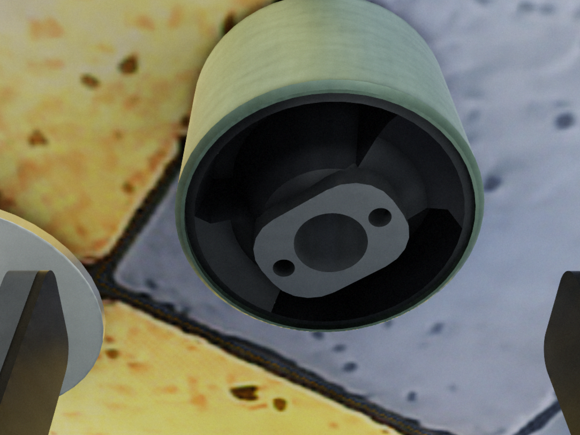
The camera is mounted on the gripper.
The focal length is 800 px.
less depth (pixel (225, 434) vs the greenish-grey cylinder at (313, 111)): the greenish-grey cylinder at (313, 111)
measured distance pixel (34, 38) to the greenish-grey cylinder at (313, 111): 0.077 m
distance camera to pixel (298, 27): 0.165 m
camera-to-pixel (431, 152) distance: 0.154 m
